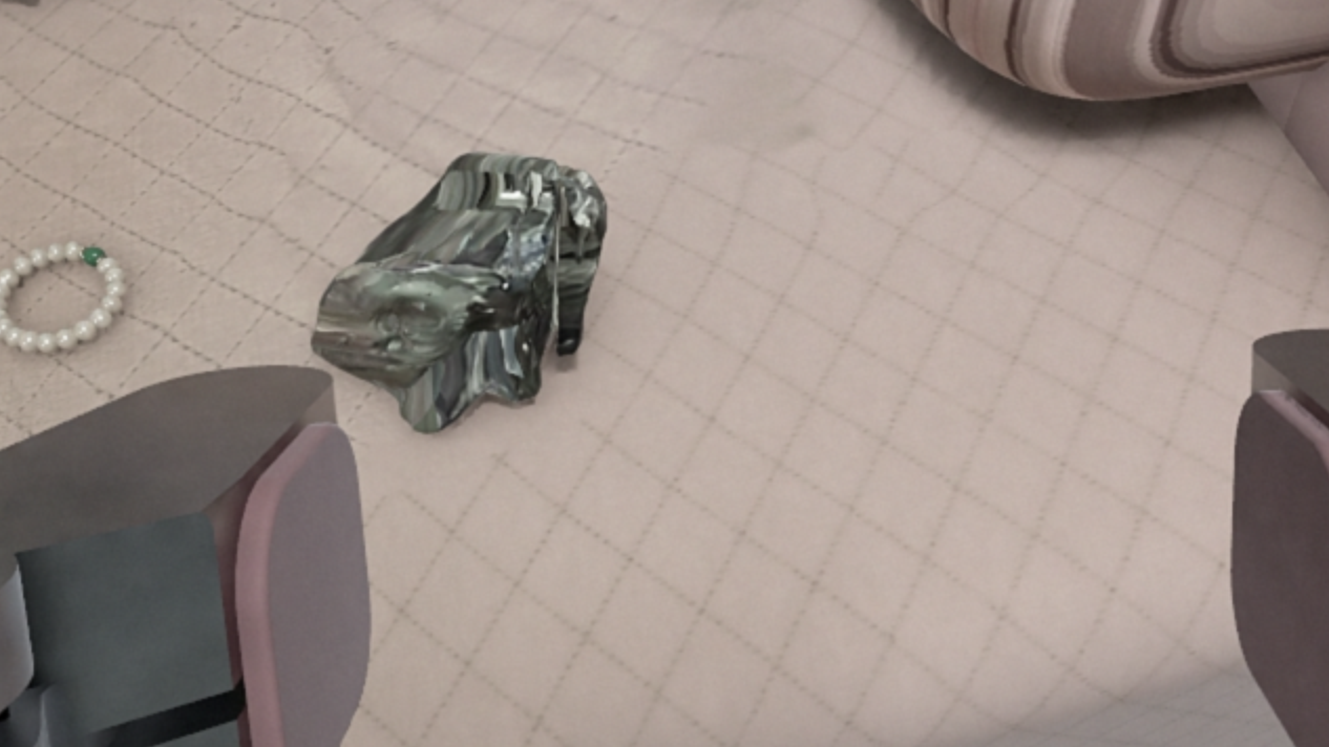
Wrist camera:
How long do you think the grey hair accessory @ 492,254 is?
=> around 128 mm
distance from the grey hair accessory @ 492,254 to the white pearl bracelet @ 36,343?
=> around 224 mm
